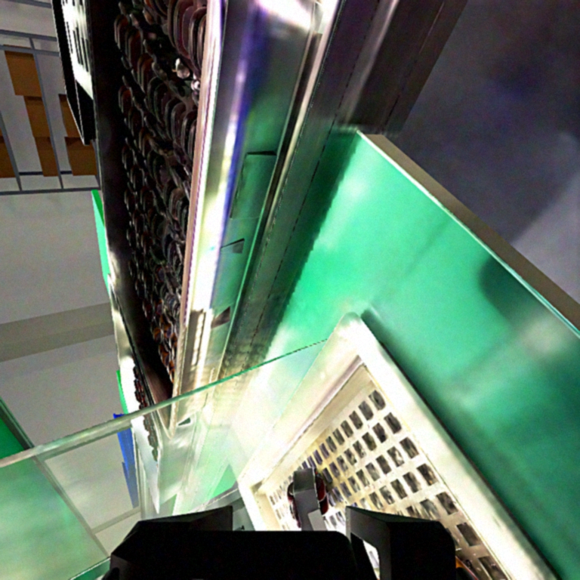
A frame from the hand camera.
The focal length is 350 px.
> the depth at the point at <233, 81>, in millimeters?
157 mm
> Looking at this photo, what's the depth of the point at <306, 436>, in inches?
12.7 in
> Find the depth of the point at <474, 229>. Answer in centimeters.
17.9 cm
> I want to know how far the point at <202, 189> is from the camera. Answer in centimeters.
17.4 cm
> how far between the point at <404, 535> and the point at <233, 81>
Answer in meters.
0.186 m
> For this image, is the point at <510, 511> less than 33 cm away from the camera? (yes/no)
yes
